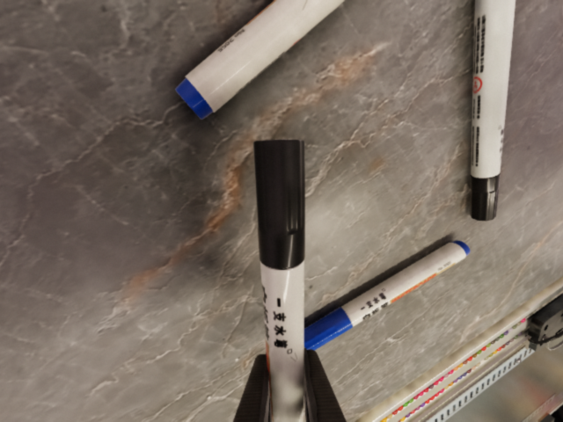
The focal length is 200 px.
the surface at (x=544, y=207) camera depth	178mm.
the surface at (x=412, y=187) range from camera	125mm.
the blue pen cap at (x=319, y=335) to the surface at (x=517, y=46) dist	211mm.
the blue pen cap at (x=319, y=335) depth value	127mm.
